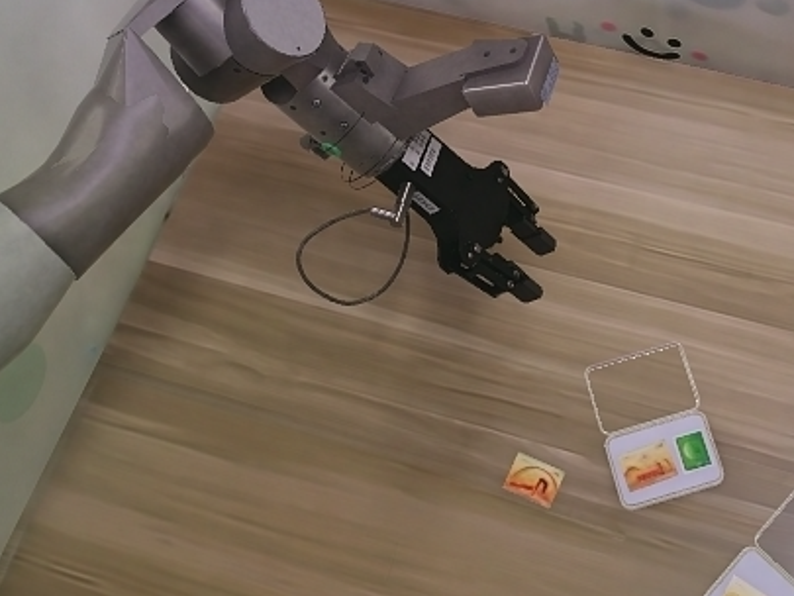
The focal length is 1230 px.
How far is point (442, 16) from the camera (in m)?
1.158
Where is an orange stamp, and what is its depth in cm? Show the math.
Position in the image: (530, 475)
Opposite edges: (511, 470), (556, 490)
Span in pixels = sqrt((556 - 511)**2 + (490 - 470)**2) = 49 px
Physical span ~ 3.8 cm
Depth = focal length * physical span / span in pixels = 1230 * 3.8 / 49 = 95.4 cm
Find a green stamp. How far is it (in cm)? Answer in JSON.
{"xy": [687, 451], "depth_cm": 94.0}
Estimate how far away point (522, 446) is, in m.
0.960
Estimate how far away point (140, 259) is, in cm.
105.0
